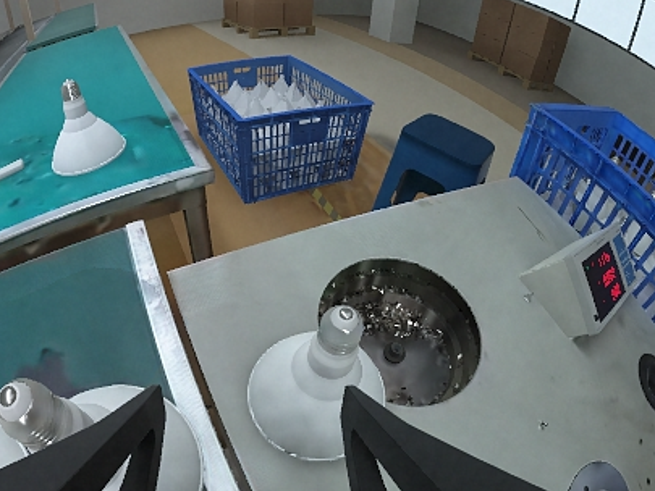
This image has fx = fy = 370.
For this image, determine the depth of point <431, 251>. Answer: I'd say 44.8 cm.
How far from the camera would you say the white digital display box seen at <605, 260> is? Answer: About 40.1 cm.
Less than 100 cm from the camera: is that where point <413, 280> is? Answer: yes
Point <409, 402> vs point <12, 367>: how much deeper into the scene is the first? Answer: I'd say 18.2 cm.
